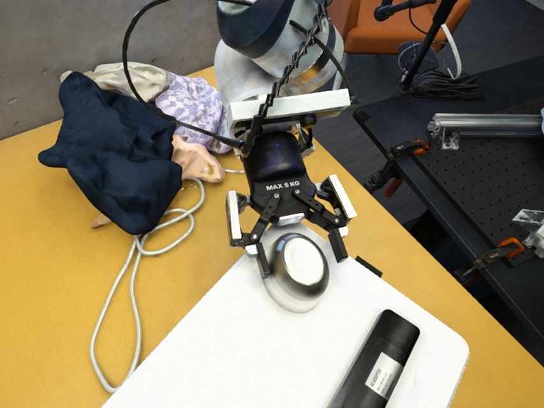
The estimated depth of the dark cloth seen at (134, 191) from the camera is twenty-two inches.
The estimated distance from the power brick seen at (386, 351) to point (481, 396) is eleven inches.
The distance from the camera to point (167, 242) is twenty-four inches.
Comparing the pink cloth seen at (193, 165) with the metal container seen at (298, 291), the nearer to the camera is the metal container.
The power brick seen at (386, 351) lies at roughly sixteen inches from the camera.
In terms of distance to the camera, between point (90, 246) and point (337, 84) the larger belongs to point (337, 84).
In this image, the depth of point (118, 101) is roughly twenty-five inches.
